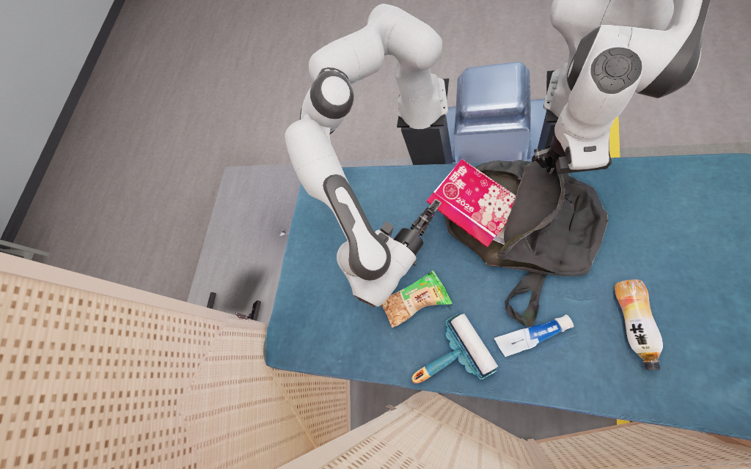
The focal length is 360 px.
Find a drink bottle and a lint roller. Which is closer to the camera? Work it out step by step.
Drink bottle: at (636, 308), depth ≈ 86.6 cm
Lint roller: at (471, 343), depth ≈ 95.6 cm
Depths: 86.6 < 95.6
Closer: drink bottle
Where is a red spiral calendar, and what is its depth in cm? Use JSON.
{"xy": [478, 201], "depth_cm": 101.2}
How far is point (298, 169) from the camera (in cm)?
86.1
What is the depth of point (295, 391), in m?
1.269
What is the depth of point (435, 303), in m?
1.031
